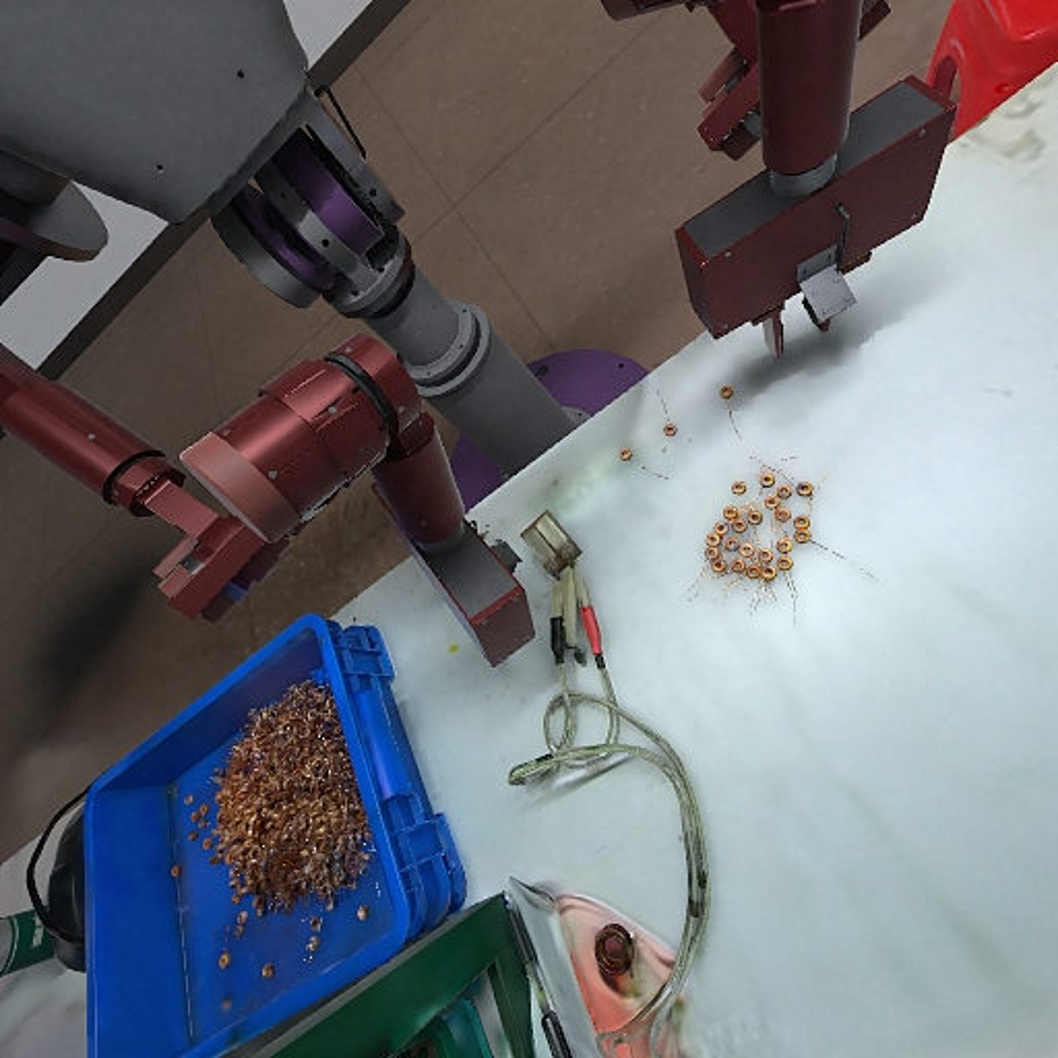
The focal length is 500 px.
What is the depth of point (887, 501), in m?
0.43
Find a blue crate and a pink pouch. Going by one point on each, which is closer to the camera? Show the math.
Blue crate: at (170, 1013), depth ≈ 56.9 cm
Pink pouch: at (606, 1001), depth ≈ 40.2 cm
Comparison: 40.2 < 56.9
Answer: pink pouch
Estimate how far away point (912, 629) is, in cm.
39.5
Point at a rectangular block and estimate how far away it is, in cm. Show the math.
Pixel: (552, 556)
Edges: (535, 556), (565, 532)
Size in pixels = √((565 - 535)² + (556 - 532)²) = 38 px
Real size ≈ 4.3 cm
Distance = focal length × real size / size in pixels = 500 × 4.3 / 38 = 56.6 cm
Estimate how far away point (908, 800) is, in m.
0.37
